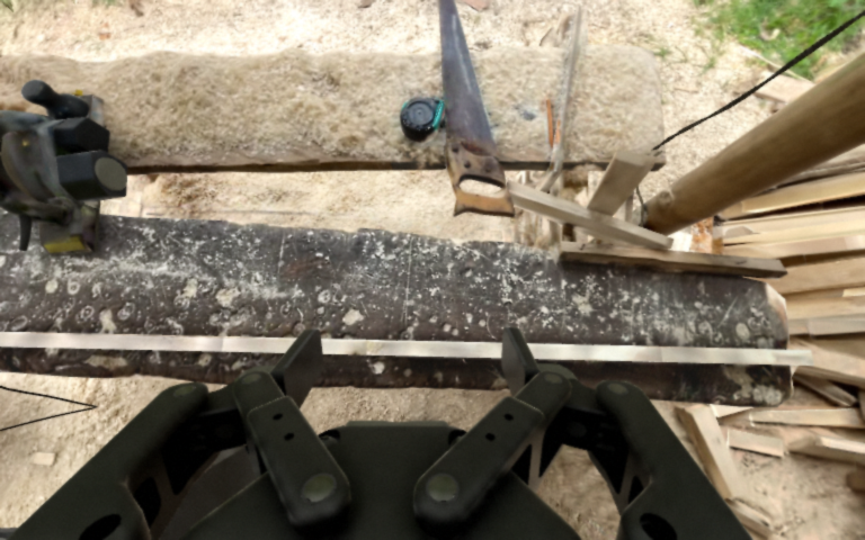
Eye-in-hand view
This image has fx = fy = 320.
What is the lateral distance, with direction, from the gripper tips to the point at (543, 288)?
20.3 cm to the right
What is the lateral distance, with direction, from the gripper tips to the point at (579, 351)?
24.7 cm to the right
What is the lateral distance, with direction, from the gripper tips to the point at (475, 357)?
7.8 cm to the right
Tell me whether the jaws would still fall short of the point at (543, 288) once pushed 20 cm along their axis.
yep
Does pointing the jaws straight at the point at (475, 357) require an upward or a downward shift in the gripper camera image?
down
What is the vertical displacement of the point at (579, 351) from the gripper axis in the gripper frame?
19.6 cm down
